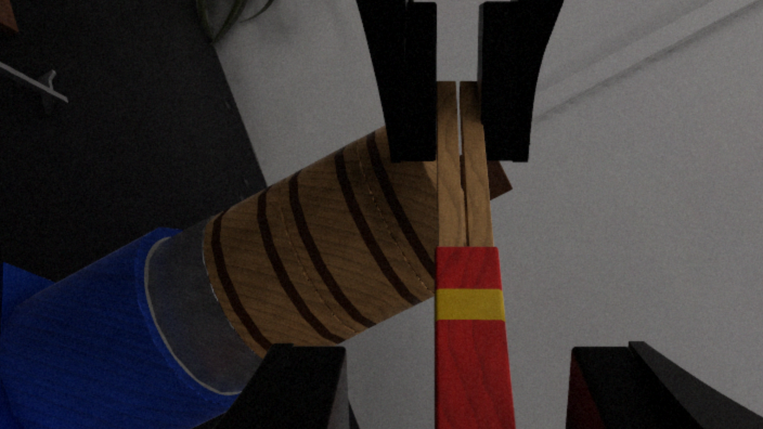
Query: How far ahead, along the approach direction, is the banded wooden container at (266,259) from the gripper fingers, in metres?
Result: 0.117
Query: How far ahead, along the approach direction, is the stove at (67,356) from the gripper fingers, in metres?
Result: 0.111
Query: How far ahead, along the approach direction, is pixel (3,340) from the gripper fingers, in metres?
Result: 0.123
Query: How far across, left or right, is the banded wooden container at (266,259) from the jaws, in metres?
Result: 0.065 to the left
Query: With respect to the gripper, is the stove at (67,356) located on the left or on the right?
Result: left
